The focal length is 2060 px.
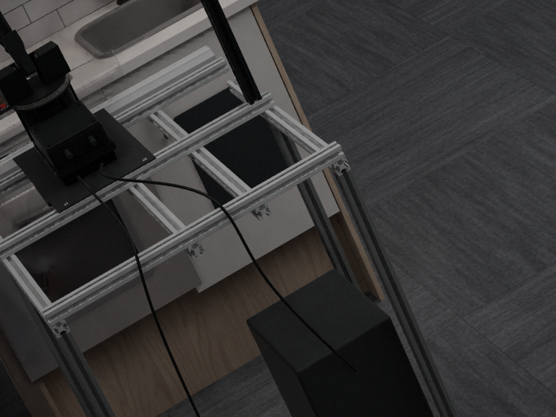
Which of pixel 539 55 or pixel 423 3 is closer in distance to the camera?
pixel 539 55

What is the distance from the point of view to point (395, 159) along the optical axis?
4.112m

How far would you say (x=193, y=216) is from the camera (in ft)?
11.454

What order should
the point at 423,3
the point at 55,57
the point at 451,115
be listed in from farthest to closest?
the point at 423,3 > the point at 451,115 > the point at 55,57

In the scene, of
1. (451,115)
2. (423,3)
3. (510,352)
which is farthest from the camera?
(423,3)

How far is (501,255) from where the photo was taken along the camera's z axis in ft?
11.999

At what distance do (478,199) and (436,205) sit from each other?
87 mm

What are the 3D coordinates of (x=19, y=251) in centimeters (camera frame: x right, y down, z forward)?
(-42.4, 7.1, 339.2)

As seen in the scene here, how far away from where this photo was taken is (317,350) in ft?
9.684

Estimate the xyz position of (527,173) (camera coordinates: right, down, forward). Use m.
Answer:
(0.467, -0.066, 3.866)

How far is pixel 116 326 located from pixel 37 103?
57.0cm

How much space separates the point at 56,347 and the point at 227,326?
2.184 feet

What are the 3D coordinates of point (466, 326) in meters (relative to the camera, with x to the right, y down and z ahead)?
(0.321, 0.201, 3.510)

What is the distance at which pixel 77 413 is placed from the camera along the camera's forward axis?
11.776 ft

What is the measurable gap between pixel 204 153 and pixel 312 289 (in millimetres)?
279

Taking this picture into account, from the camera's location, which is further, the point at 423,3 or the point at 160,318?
the point at 423,3

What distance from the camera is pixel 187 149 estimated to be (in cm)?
300.7

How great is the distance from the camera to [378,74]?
4467mm

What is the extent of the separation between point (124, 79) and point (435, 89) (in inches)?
43.51

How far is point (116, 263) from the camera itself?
3.465 m

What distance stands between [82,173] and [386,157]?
1.225 metres

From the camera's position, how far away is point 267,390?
3.582 m

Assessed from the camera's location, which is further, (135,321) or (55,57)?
(135,321)
